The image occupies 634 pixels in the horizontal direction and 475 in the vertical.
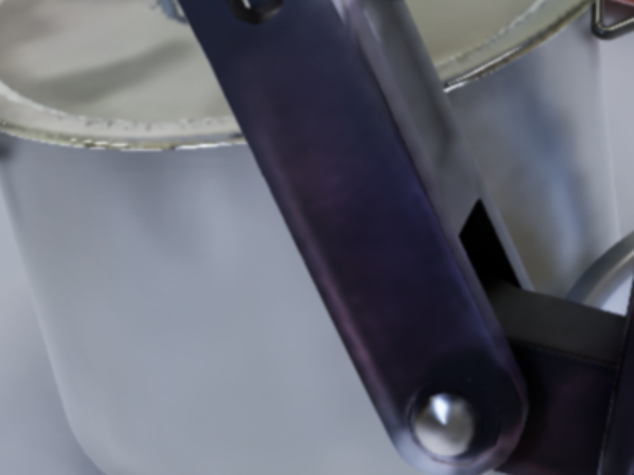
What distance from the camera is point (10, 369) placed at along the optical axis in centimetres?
33.7

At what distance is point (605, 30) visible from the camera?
0.277 m

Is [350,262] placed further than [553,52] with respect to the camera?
No

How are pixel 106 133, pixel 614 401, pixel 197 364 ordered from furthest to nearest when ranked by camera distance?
pixel 197 364, pixel 106 133, pixel 614 401

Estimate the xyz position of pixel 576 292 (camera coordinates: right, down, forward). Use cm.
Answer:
(3.6, 0.8, 27.9)

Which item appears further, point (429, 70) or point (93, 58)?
point (93, 58)

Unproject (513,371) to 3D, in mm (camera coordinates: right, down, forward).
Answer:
(16, 11, 165)

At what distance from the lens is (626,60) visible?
39.7 cm

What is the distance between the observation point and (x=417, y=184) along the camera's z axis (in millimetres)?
160

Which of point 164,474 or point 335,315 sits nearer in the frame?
point 335,315

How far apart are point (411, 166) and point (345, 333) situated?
15mm

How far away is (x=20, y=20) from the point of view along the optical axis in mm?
290

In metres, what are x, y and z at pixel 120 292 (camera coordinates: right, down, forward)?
(-0.026, 0.007, 0.269)

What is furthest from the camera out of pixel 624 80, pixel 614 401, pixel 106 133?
pixel 624 80

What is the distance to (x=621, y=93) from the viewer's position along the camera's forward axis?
385mm

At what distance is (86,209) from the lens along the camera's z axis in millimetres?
264

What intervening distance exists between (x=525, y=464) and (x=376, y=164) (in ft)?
0.099

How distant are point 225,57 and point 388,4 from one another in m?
0.020

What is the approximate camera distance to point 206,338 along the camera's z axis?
0.267 metres

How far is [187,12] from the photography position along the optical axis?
160 millimetres

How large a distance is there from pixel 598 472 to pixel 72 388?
143 mm

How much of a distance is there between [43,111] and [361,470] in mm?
66
